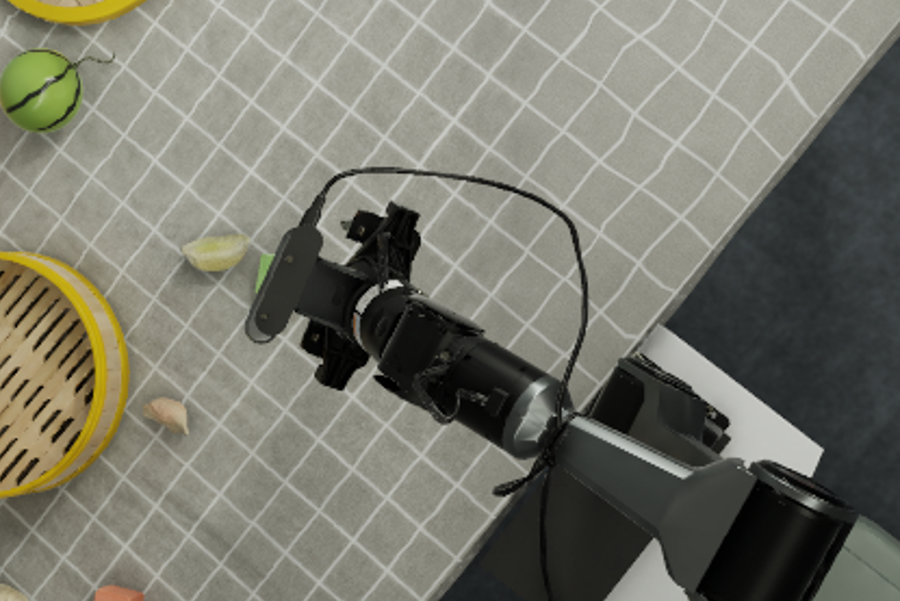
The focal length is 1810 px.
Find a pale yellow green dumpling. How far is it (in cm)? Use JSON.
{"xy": [217, 248], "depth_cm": 156.3}
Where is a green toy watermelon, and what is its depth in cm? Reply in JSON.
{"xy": [24, 81], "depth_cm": 156.3}
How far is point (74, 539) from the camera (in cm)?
162.7
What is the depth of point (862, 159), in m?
2.123
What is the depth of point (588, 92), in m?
1.481
